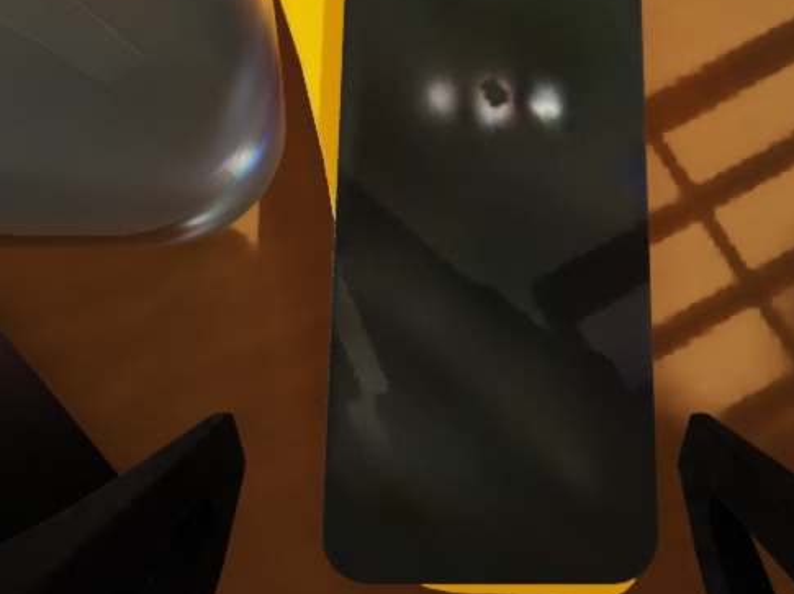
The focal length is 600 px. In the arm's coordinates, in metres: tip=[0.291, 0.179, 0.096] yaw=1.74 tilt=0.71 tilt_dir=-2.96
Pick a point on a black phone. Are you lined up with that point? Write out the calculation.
Black phone: at (542, 94)
Going straight down, the gripper lands at: (465, 431)
Error right in the picture ≈ 0.017 m
Error up in the picture ≈ 0.076 m
Picture right, in the arm's axes = (cos(yaw), sin(yaw)) = (cos(1.74), sin(1.74)) = (-0.168, 0.986)
Picture up, in the arm's axes = (-sin(yaw), cos(yaw)) = (-0.986, -0.168)
Move = error right · picture right + error up · picture up = 0.017 · (-0.168, 0.986) + 0.076 · (-0.986, -0.168) = (-0.078, 0.004) m
New position = tip + move = (0.291, 0.179) + (-0.078, 0.004) = (0.213, 0.183) m
Length of the move = √((-0.078)² + 0.004²) = 0.078 m
Lined up (within 0.02 m)? 0.078 ≥ 0.02, so no
